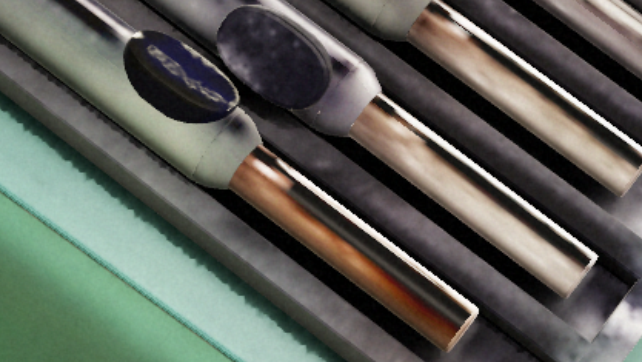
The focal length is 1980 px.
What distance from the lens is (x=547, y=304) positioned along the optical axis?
1.983ft

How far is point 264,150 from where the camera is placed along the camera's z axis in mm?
594

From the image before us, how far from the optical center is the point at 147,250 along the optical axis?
0.613m

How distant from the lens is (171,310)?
1.995ft

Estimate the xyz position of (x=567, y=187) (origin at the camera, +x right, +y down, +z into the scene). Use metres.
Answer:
(0.075, 0.002, 0.607)

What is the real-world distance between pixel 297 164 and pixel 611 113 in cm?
9.9

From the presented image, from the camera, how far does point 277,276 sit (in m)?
0.592

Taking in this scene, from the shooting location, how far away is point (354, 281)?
58.8 cm

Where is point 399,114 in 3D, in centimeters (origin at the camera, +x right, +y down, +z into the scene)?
(2.4, -2.0, 59.9)

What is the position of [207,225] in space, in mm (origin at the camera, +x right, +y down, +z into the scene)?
(-34, 13, 596)

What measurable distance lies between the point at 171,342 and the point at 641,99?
0.167m

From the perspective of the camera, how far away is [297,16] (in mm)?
604

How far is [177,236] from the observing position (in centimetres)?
61.5

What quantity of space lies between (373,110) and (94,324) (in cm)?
10.8

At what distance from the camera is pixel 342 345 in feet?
1.950

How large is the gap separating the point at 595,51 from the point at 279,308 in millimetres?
130

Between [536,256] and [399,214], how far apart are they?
0.143ft

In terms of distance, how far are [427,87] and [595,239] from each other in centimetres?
7.0
